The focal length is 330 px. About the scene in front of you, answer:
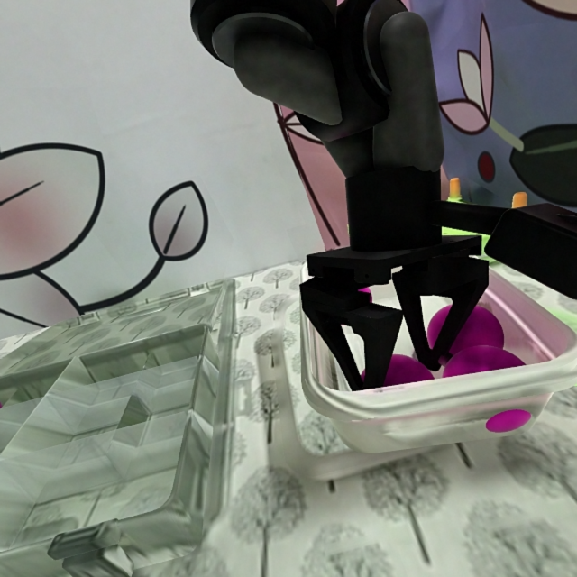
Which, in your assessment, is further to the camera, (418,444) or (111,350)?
(111,350)

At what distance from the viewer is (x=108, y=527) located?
6.82 inches

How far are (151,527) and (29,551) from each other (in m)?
0.065

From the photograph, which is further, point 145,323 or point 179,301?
point 179,301

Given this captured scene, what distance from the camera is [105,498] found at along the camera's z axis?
9.60 inches

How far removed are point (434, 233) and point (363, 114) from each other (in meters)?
0.077

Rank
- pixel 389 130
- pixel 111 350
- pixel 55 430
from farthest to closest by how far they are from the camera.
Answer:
pixel 111 350
pixel 55 430
pixel 389 130

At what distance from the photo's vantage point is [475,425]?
202mm

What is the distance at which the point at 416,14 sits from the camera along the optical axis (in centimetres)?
14.1

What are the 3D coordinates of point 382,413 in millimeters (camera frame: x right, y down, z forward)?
(53, 70, 182)

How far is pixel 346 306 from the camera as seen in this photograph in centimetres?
17.9

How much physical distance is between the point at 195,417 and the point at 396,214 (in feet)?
0.651

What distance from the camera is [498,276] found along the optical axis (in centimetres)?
25.5

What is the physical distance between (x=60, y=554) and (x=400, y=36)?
30.0 cm

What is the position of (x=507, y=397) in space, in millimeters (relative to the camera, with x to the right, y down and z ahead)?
(117, 58, 175)

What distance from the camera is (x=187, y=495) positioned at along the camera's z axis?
0.652ft

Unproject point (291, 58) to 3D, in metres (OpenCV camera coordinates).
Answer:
(0.001, -0.099, 0.140)

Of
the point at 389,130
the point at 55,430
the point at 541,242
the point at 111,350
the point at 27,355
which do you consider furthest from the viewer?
the point at 27,355

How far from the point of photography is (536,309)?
0.692 ft

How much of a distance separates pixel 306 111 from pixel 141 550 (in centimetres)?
26.0

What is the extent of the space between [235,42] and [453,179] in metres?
0.441

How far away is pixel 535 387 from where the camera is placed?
171mm

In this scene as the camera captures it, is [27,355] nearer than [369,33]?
No
